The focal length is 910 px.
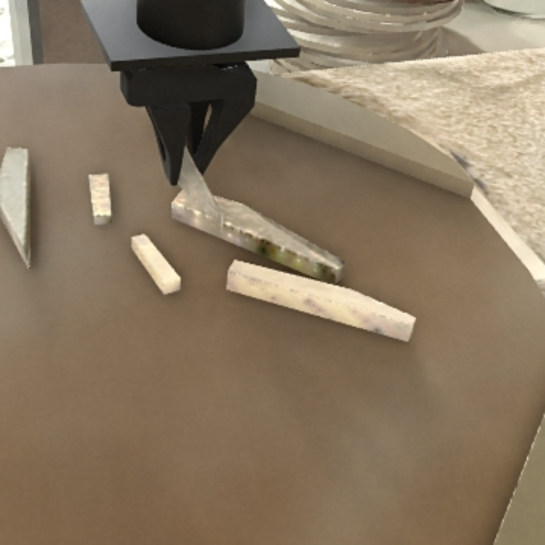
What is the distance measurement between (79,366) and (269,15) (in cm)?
22.1

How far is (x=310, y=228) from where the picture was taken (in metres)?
0.608

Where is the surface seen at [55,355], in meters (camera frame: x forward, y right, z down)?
(0.507, -0.119, 0.046)

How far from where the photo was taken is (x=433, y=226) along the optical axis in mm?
622

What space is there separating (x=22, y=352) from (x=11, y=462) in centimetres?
7.3

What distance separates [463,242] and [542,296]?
67mm

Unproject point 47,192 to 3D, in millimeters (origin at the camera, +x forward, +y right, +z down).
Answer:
(612, -147, -53)

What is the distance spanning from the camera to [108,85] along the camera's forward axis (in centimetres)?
71.3

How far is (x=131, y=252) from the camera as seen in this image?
0.575m

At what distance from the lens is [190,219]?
595mm

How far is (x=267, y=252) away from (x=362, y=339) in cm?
8.7

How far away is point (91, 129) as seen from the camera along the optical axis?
2.192 ft

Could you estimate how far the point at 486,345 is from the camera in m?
0.542

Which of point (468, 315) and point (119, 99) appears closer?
point (468, 315)

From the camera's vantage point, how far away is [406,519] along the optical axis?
1.465ft

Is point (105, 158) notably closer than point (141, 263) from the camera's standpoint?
No

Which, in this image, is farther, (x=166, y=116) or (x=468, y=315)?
(x=468, y=315)
